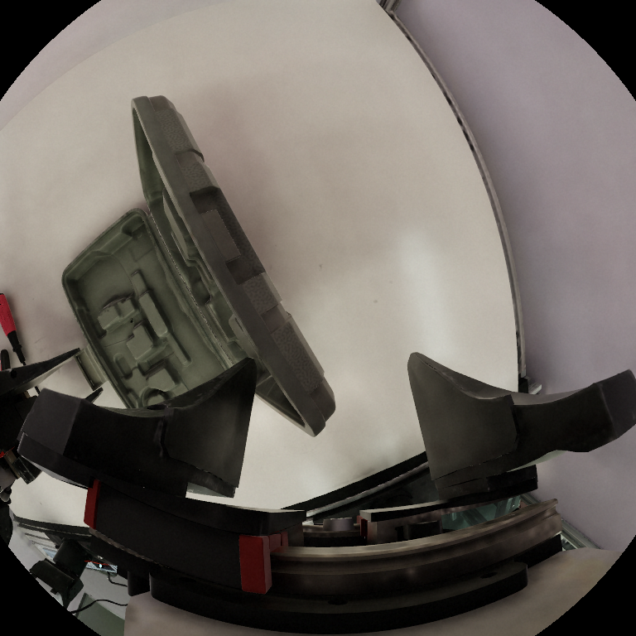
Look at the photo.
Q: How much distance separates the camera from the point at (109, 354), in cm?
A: 20.5 cm
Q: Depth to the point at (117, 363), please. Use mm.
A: 210 mm
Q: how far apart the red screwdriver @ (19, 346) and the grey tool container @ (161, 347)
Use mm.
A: 232 mm
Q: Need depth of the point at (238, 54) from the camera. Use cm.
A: 19.2 cm
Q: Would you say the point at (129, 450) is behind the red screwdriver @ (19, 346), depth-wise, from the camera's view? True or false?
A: False
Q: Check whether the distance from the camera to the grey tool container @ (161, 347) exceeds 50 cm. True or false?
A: False
